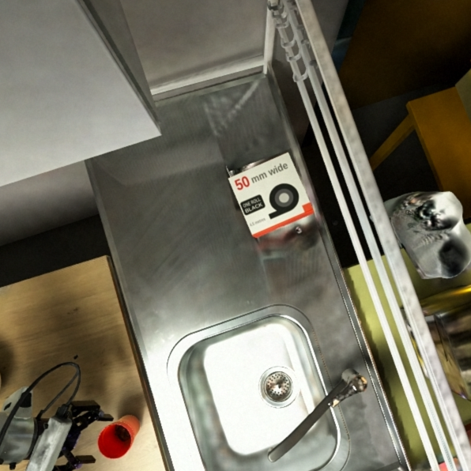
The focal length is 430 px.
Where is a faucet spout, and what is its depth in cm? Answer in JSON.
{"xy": [286, 446], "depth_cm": 96.0}
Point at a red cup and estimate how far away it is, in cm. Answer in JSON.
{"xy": [117, 446], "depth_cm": 99.5}
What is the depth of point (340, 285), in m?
1.140
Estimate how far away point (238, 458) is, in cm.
120.9
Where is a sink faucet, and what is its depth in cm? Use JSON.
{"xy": [357, 384], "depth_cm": 101.1}
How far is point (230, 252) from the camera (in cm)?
113.4
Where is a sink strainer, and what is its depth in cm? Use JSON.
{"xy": [274, 382], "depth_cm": 127.1}
